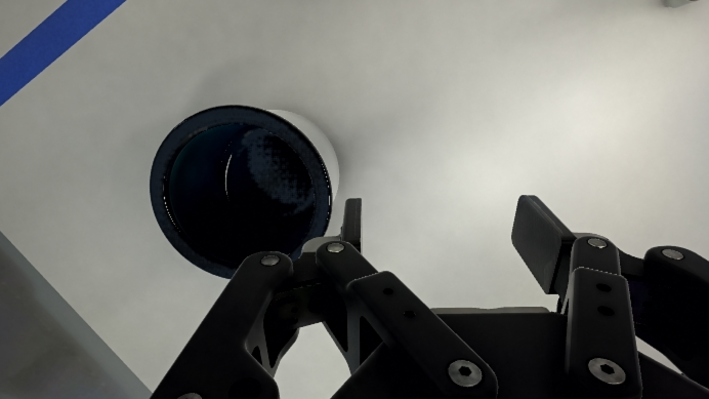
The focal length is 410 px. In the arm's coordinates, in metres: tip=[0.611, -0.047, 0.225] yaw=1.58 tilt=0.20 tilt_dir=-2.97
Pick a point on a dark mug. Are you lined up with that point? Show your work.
Dark mug: pixel (258, 160)
Spot straight below the gripper: (407, 161)
Offset right in the picture ≈ -0.112 m
Offset up in the picture ≈ 0.003 m
Picture right, in the arm's axes = (cos(yaw), sin(yaw)) = (cos(1.58), sin(1.58)) = (-0.009, 1.000)
Picture up, in the arm's axes = (-sin(yaw), cos(yaw)) = (-1.000, -0.009)
Move = offset right × picture right + offset up × picture up = -0.112 × (-0.009, 1.000) + 0.003 × (-1.000, -0.009) = (-0.002, -0.112) m
New position = tip + move = (0.611, -0.047) + (-0.002, -0.112) = (0.609, -0.159) m
Distance to move = √((-0.002)² + (-0.112)²) = 0.112 m
Lined up (within 0.02 m)? 0.112 ≥ 0.02, so no
